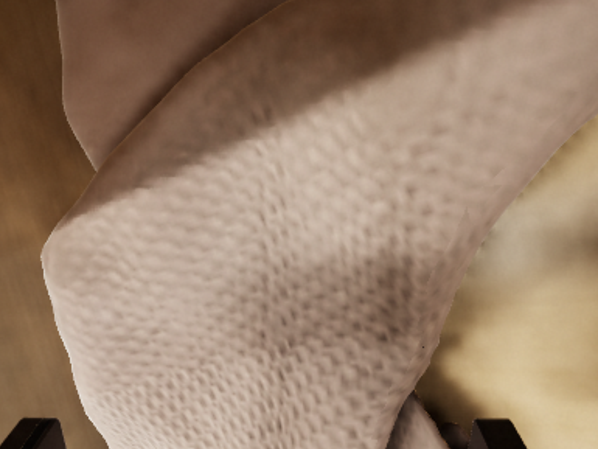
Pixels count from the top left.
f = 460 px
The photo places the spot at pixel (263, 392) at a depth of 13.6 centimeters.
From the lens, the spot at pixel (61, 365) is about 19.8 centimeters away.
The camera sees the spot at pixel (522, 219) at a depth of 11.4 centimeters.
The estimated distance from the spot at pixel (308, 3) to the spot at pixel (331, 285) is 6.5 centimeters.
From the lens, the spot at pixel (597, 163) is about 10.2 centimeters away.
